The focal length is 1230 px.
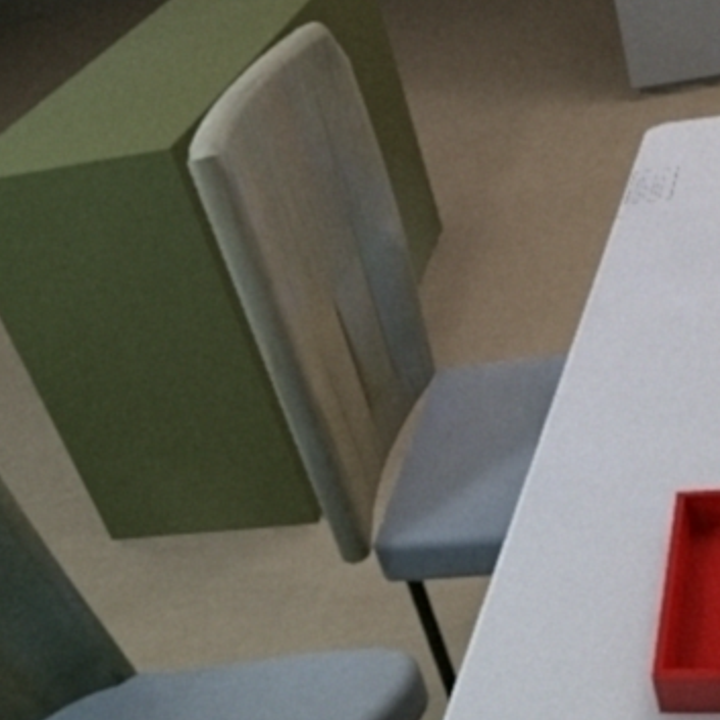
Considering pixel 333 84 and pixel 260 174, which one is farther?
pixel 333 84

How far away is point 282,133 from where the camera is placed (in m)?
1.589

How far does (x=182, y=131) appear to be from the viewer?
2179mm

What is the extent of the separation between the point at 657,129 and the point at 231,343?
900 mm

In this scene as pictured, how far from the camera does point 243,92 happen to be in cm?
151.0

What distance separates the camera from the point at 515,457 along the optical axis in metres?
1.719

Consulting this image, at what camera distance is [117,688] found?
1.564m

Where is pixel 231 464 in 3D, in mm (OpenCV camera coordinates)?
(-252, 206, 2492)

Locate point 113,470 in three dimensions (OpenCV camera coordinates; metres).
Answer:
(-0.499, 0.223, 2.581)

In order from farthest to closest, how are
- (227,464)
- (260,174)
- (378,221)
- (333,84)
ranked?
(227,464), (378,221), (333,84), (260,174)

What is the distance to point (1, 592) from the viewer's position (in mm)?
1492

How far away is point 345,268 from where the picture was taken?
1.741m

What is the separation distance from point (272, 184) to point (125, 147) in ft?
2.418

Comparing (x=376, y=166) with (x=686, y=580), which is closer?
(x=686, y=580)

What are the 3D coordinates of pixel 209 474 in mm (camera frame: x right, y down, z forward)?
(-300, 229, 2522)

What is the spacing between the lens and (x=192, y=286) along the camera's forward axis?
227.4 centimetres

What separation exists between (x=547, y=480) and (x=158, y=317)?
1278 mm

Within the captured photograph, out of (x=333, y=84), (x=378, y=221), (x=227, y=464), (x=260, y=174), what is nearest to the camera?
(x=260, y=174)

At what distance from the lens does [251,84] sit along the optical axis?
5.032ft

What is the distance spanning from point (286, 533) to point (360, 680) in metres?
1.101

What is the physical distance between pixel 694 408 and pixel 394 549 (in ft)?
1.804

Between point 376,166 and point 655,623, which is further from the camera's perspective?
point 376,166

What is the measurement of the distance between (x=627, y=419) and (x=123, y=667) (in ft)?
2.379
